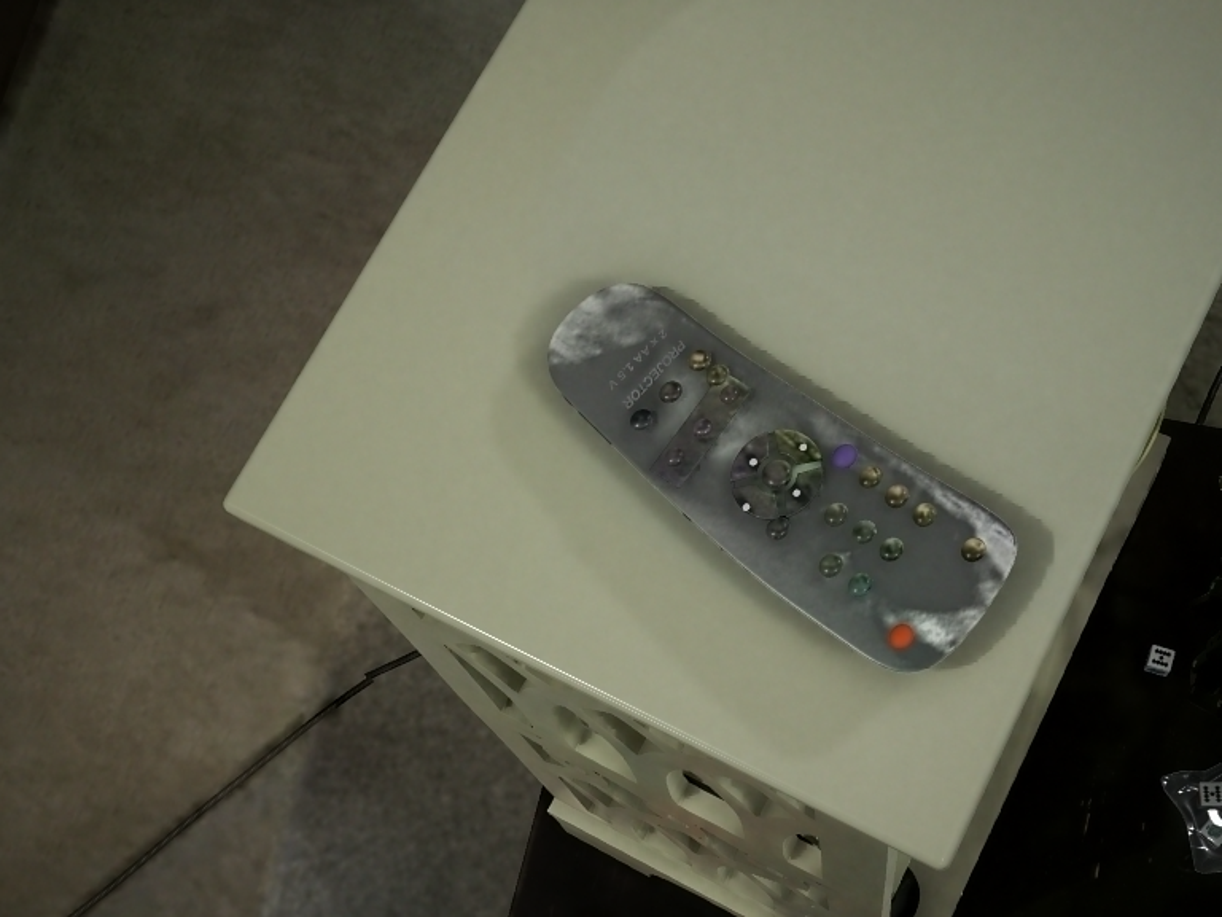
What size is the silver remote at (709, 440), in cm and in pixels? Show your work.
Real size ≈ 16.0 cm
Opposite edges: (552, 337), (979, 618)
Size in pixels = sqrt((979 - 552)^2 + (618 - 337)^2) = 511 px
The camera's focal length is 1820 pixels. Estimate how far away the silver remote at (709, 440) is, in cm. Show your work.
Depth = focal length * real size / size in pixels = 1820 * 16.0 / 511 = 57.0 cm
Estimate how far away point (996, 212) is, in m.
0.59
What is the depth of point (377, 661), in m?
1.75
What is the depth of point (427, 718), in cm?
172.4
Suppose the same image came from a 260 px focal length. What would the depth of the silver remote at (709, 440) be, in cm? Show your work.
Depth = focal length * real size / size in pixels = 260 * 16.0 / 511 = 8.1 cm
